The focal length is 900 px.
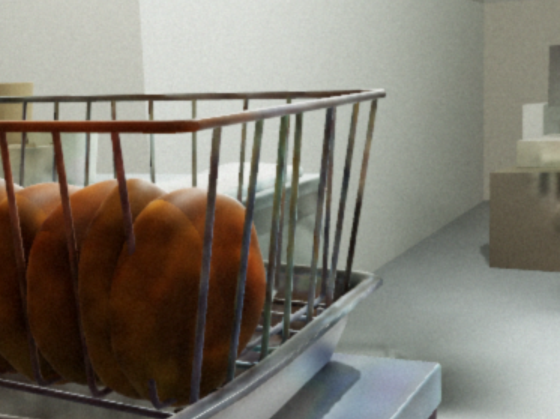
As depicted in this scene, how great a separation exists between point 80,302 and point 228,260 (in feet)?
0.199

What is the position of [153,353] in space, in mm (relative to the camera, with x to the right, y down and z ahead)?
(-46, 53, 329)

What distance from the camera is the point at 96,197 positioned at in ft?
1.200

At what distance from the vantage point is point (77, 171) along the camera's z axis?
1.688 metres

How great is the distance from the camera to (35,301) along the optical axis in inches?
13.50

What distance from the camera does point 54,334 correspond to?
345 millimetres

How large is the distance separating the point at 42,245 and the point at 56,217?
15 mm

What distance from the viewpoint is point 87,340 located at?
1.105 ft

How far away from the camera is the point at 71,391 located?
45.4cm

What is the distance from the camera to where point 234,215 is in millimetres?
363

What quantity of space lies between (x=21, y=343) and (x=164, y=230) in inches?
3.31

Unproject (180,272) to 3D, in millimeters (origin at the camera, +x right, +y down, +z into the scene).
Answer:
(-36, 23, 331)

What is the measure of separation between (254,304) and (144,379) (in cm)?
6.2

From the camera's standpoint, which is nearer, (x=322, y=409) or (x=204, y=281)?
(x=204, y=281)

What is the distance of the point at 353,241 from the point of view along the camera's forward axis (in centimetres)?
48.0

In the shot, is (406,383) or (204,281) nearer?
(204,281)
